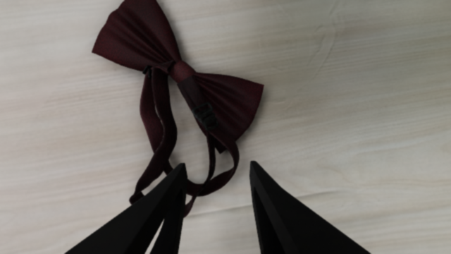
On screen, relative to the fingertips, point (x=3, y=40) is higher.
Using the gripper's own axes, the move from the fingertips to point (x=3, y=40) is 158 millimetres to the left, 65 millimetres up and 70 millimetres forward.
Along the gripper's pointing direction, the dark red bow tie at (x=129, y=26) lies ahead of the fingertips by 58 millimetres.
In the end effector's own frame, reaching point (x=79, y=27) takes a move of 102 millimetres to the left, 73 millimetres up and 73 millimetres forward.
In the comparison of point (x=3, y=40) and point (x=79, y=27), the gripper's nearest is point (x=79, y=27).
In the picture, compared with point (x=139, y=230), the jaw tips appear higher.
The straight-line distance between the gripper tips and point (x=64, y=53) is 144 millimetres.
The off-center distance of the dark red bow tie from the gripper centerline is 59 millimetres to the left.
